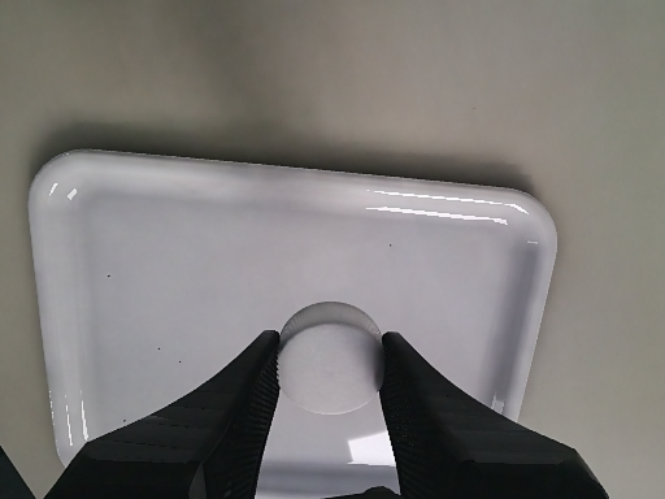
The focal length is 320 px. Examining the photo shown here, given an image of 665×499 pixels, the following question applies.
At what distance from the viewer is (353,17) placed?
5.93 inches

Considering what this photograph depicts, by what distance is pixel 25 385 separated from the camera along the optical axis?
0.188 m

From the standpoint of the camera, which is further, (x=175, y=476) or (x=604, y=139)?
(x=604, y=139)

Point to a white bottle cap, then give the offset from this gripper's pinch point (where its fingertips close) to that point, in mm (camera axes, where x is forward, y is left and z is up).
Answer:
(342, 365), offset (-9, -4, -1)

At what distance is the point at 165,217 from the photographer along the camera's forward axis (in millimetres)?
167

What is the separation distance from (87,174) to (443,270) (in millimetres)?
185

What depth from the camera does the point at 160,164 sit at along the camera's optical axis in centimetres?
15.1

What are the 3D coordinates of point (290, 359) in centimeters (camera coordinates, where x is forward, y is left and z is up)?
(11.1, 1.4, -3.7)

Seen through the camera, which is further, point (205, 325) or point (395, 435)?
point (205, 325)

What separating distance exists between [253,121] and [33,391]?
7.94 inches

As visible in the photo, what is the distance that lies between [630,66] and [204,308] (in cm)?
24.8

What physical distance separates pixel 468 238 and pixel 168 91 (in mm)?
167

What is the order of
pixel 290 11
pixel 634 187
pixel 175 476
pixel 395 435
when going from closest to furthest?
1. pixel 175 476
2. pixel 395 435
3. pixel 290 11
4. pixel 634 187

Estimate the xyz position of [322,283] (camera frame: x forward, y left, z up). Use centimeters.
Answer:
(17.6, 0.5, -1.9)

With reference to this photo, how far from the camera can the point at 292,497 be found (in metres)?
0.195

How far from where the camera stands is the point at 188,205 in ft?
0.543

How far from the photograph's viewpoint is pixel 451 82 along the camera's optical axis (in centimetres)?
15.8

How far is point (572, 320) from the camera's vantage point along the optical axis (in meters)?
0.187
